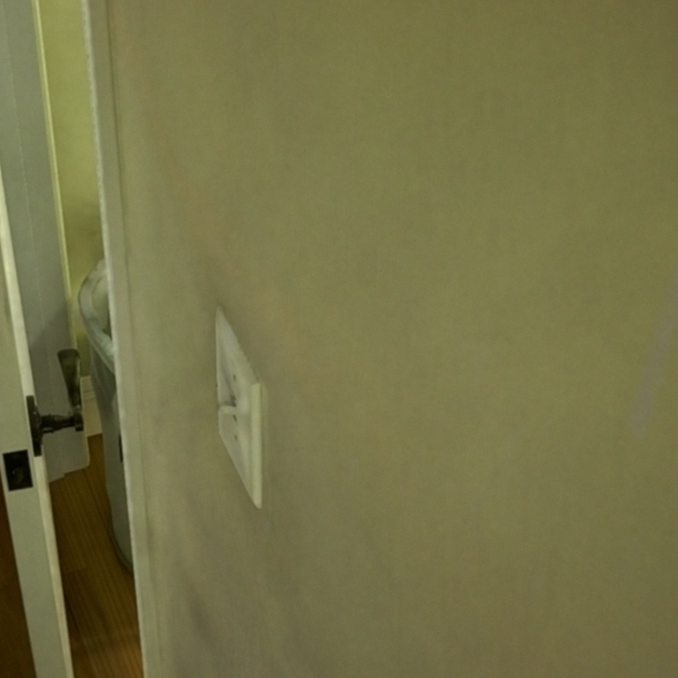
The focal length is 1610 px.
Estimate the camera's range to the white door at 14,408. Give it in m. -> Roughly 1.58 m
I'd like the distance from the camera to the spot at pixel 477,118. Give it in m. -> Roughly 0.64 m
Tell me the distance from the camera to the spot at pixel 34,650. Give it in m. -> Roughly 1.85 m
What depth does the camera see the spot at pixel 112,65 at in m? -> Roughly 1.27 m
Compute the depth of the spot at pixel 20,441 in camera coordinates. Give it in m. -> Roughly 1.61 m
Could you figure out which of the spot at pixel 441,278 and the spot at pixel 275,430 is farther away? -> The spot at pixel 275,430
